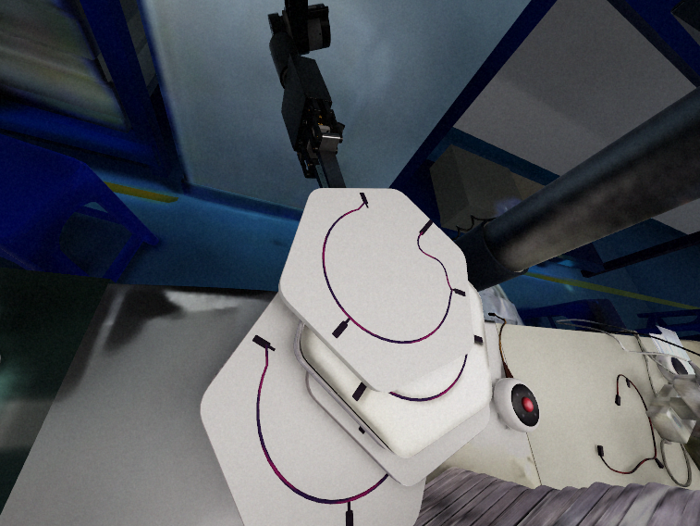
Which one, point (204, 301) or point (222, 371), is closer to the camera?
point (222, 371)

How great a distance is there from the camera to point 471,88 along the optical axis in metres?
0.863

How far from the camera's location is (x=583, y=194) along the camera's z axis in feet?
1.325

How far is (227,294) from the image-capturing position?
1.135 feet

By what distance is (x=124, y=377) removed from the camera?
0.877ft

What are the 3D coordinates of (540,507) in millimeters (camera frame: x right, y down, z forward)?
(187, 240, 234)

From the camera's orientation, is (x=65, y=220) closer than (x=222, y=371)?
No

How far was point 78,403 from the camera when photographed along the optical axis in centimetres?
24.6

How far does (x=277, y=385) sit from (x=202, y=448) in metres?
0.135

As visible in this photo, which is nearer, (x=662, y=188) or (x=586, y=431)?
(x=662, y=188)

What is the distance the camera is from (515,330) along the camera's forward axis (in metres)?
0.550

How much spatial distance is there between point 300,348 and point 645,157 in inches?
21.07

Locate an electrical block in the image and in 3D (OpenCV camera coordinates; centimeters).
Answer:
[673,429], at (76.9, 39.6, 56.8)

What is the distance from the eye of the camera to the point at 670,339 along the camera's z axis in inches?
32.61

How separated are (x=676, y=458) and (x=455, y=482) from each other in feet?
2.346

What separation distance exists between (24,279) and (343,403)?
385 millimetres

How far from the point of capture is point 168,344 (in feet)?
0.969

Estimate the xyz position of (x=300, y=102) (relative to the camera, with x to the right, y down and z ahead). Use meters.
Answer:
(-0.071, -0.230, 0.344)
